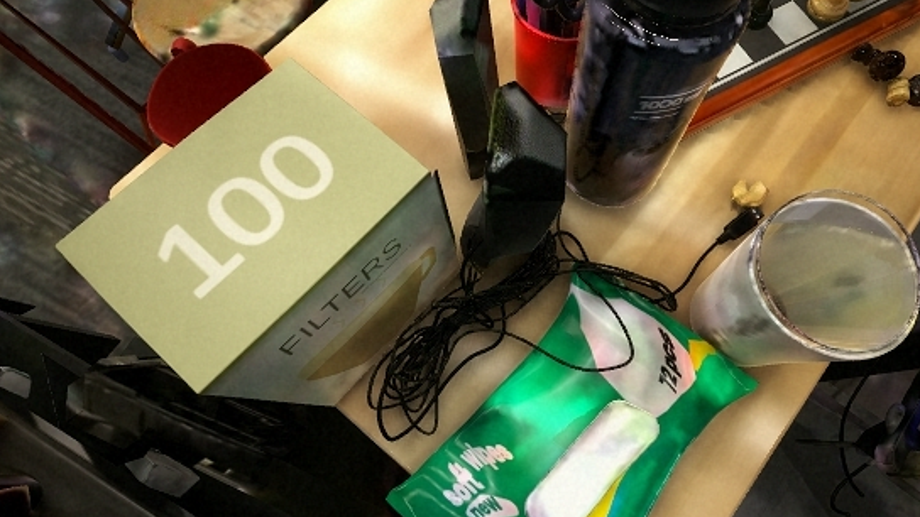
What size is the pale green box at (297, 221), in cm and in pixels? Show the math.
Actual span: about 15.6 cm
Edge pixels: (161, 358), (385, 134)
Apparent span = sqrt((385 - 161)^2 + (358 - 134)^2) = 317 px
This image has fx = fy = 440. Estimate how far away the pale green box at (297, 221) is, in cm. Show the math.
Depth = focal length * actual span / apparent span = 440 * 15.6 / 317 = 21.7 cm
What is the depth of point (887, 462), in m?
0.475
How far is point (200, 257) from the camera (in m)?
0.218
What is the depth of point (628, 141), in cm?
30.2
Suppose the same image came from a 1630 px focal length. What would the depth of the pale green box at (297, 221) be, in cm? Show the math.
Depth = focal length * actual span / apparent span = 1630 * 15.6 / 317 = 80.2 cm
